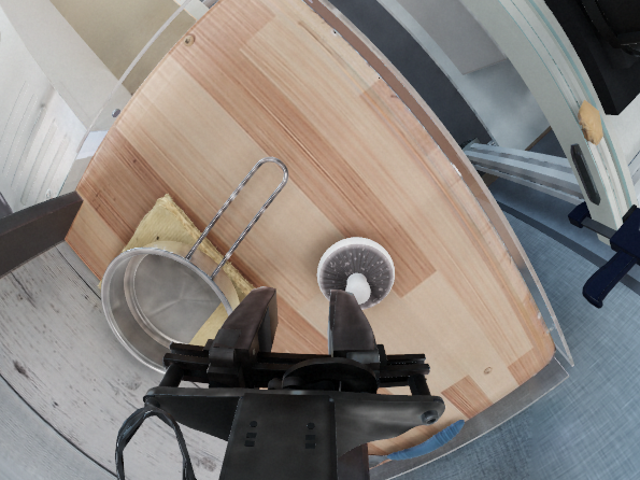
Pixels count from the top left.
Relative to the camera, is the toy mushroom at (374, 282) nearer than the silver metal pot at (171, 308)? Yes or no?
yes
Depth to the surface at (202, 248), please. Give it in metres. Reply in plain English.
It's 0.189 metres away.
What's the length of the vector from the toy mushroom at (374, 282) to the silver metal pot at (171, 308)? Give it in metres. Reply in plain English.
Just about 0.142 metres.
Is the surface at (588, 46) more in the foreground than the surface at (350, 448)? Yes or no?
no
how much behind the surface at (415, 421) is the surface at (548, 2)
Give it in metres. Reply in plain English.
Depth difference is 0.045 metres.
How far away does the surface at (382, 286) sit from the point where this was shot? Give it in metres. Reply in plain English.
Roughly 0.177 metres.
